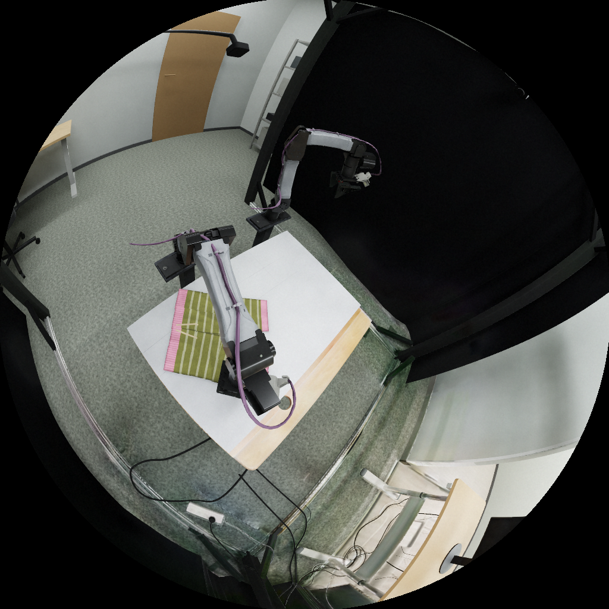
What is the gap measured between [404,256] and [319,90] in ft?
4.599

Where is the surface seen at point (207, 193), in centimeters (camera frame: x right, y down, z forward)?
(-94.5, -107.8, 171.0)

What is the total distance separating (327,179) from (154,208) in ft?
4.920

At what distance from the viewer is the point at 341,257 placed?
180.7cm

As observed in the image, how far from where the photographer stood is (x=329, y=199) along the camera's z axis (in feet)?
5.091

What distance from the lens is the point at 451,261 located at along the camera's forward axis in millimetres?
1143

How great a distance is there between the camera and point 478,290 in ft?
3.773

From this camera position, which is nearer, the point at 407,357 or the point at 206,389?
the point at 206,389

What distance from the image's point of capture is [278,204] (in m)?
0.799

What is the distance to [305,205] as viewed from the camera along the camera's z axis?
173.3 centimetres

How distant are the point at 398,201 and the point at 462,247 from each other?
524mm

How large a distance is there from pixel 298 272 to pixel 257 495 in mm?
1229

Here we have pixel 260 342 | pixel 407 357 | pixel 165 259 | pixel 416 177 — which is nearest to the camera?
pixel 260 342

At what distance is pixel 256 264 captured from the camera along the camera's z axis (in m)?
0.812

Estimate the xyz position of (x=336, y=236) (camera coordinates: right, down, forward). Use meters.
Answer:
(0.274, -0.576, 1.713)

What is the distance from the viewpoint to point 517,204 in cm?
64.7

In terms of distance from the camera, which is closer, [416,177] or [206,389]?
[206,389]

